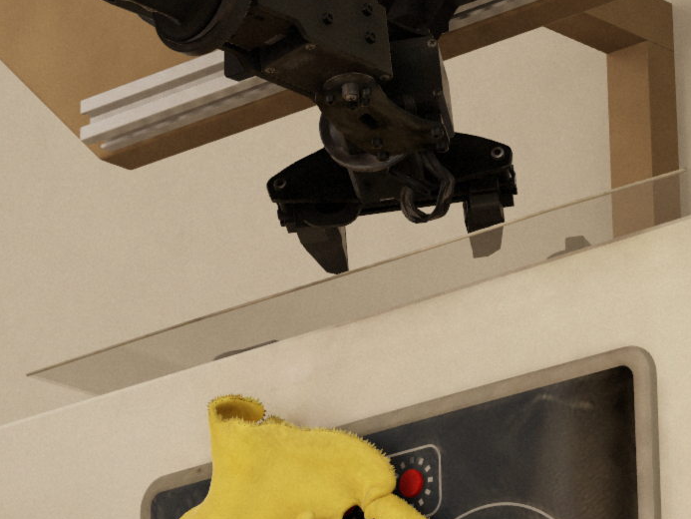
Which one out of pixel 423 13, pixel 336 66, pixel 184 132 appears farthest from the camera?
pixel 184 132

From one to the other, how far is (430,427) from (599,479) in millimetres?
95

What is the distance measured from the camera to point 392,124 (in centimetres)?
158.2

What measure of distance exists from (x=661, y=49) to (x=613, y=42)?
28mm

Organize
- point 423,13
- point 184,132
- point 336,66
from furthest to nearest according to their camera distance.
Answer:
1. point 184,132
2. point 423,13
3. point 336,66

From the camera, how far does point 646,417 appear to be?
156.9 cm

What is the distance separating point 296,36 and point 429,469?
206mm

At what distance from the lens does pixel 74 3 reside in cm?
189.1

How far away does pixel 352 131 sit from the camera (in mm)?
1584

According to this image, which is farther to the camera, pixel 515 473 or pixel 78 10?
pixel 78 10

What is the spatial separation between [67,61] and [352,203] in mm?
265

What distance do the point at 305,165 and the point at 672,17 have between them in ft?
2.294

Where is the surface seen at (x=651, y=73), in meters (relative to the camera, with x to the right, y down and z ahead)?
(0.173, -0.105, 2.303)

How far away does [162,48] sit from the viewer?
184.1 cm

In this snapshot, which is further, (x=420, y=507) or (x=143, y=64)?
(x=143, y=64)

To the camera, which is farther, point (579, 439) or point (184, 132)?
point (184, 132)

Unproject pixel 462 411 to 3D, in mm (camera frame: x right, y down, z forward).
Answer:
(47, 61, 1636)

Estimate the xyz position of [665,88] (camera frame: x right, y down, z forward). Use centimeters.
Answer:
(18.2, -9.7, 231.0)

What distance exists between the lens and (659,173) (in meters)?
2.286

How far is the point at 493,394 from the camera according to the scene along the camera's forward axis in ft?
5.337

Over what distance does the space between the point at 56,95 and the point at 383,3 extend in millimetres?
252

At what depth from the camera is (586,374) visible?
1.595m

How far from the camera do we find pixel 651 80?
2.302 meters
